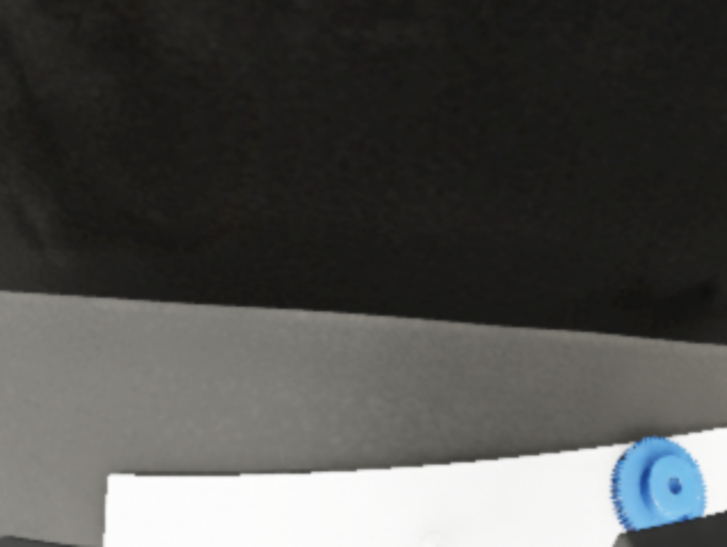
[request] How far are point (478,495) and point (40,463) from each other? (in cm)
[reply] 23.1 cm
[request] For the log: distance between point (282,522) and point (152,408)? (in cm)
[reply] 9.4 cm
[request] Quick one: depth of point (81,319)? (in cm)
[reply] 28.3 cm
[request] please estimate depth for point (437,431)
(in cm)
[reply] 25.8 cm
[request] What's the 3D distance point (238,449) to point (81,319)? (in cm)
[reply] 13.2 cm
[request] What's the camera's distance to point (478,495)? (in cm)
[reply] 23.1 cm
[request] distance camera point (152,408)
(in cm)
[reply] 25.4 cm
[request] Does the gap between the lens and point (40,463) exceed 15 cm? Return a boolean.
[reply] true
